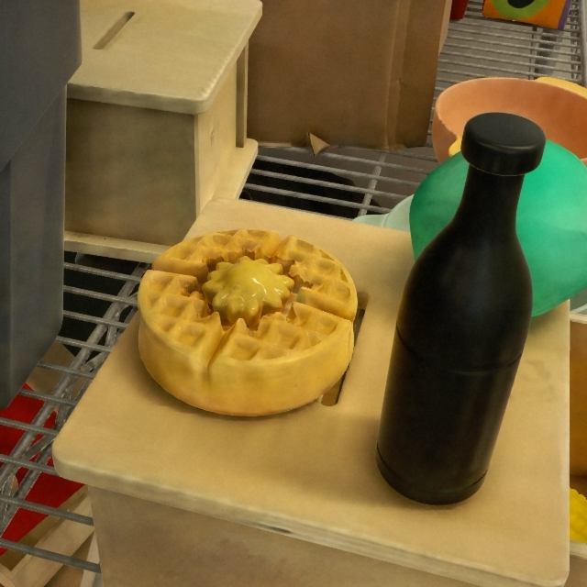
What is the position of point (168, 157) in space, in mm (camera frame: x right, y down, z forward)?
(-68, -74, 454)

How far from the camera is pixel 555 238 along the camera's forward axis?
262mm

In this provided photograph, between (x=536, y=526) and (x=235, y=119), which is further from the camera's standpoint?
(x=235, y=119)

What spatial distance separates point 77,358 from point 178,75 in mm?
158

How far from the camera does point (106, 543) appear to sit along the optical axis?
27.5 cm

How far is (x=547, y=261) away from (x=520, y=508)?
0.252ft

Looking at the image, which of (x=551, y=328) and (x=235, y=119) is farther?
(x=235, y=119)

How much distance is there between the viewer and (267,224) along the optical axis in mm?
339

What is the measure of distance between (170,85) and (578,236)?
24.5 centimetres

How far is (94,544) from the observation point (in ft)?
2.585

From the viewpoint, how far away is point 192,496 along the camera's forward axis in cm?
23.4

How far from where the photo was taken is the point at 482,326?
7.60 inches

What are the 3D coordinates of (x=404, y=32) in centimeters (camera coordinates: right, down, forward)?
(7.5, -17.8, 57.0)

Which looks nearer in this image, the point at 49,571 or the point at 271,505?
the point at 271,505

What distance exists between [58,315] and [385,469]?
0.791ft

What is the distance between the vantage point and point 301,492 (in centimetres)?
23.6

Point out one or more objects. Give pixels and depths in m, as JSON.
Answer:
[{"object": "black toy bottle", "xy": [486, 320], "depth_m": 0.192}, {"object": "toy waffle", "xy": [246, 350], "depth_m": 0.249}]

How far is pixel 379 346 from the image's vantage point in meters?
0.286
